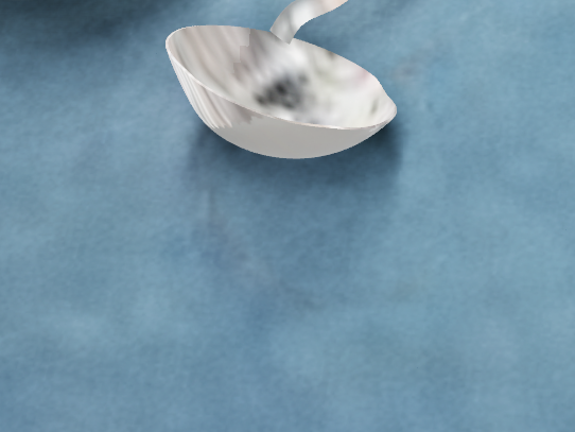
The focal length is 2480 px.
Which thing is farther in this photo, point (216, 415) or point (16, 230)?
point (16, 230)

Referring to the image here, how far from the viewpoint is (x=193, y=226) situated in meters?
0.773

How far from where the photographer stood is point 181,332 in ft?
2.466

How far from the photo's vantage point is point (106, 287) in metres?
0.766

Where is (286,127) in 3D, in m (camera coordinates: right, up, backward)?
(0.000, 0.026, -0.732)

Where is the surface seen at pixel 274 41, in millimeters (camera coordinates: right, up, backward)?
(-4, 56, -796)

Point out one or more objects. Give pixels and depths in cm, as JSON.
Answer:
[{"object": "silver ladle", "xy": [296, 94], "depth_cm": 79.1}]

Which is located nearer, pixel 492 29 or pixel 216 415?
pixel 216 415

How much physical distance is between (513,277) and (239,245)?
0.087 metres

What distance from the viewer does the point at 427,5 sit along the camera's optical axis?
0.806 m

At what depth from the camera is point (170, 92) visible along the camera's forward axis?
0.805 meters

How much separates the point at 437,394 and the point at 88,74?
0.173m

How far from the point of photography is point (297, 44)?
2.615ft

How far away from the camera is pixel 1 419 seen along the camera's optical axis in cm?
74.6

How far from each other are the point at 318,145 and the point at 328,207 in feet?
0.104

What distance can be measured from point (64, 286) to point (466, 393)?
133 millimetres

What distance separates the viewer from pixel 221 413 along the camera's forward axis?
0.733m
